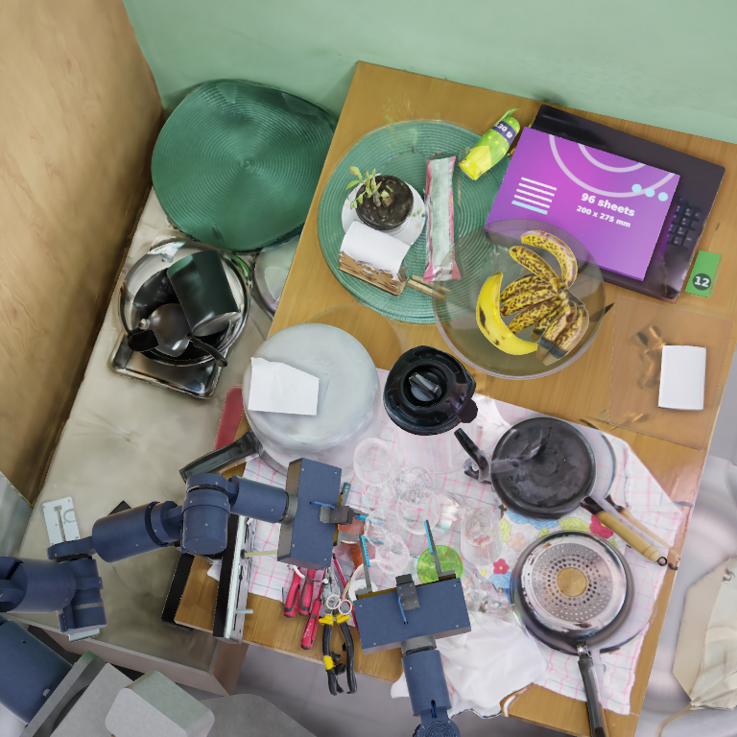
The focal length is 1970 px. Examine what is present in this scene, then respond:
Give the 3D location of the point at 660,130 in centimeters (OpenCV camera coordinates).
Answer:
(52.1, -42.5, 350.4)

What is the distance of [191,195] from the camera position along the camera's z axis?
3.824 metres

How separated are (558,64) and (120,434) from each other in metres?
1.070

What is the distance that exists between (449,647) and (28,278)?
40.17 inches

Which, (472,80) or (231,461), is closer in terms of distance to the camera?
(231,461)

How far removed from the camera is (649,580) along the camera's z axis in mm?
3237

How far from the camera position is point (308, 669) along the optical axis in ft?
13.055

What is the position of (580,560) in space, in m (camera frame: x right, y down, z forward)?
(0.344, 0.313, 3.200)

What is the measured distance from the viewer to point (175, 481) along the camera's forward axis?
3.655m

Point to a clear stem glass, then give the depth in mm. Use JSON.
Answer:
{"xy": [379, 528], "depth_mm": 3090}

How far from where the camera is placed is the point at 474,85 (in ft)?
11.677

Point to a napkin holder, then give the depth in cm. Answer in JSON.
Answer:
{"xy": [369, 261], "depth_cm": 339.8}

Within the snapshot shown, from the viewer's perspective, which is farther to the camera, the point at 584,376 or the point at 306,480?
the point at 584,376

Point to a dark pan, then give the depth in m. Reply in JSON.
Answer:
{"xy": [558, 455], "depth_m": 3.286}

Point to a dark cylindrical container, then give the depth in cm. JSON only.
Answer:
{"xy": [200, 274], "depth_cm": 360.4}

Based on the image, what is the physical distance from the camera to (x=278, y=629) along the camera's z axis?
3255 mm

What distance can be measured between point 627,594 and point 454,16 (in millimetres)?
1014

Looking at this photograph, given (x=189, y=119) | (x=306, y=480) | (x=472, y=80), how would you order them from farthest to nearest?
(x=189, y=119) → (x=472, y=80) → (x=306, y=480)

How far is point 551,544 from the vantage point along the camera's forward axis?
3214mm

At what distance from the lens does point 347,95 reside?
357.2 cm

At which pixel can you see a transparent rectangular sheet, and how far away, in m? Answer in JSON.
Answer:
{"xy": [633, 354], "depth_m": 3.363}

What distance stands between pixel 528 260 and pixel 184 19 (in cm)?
82.6
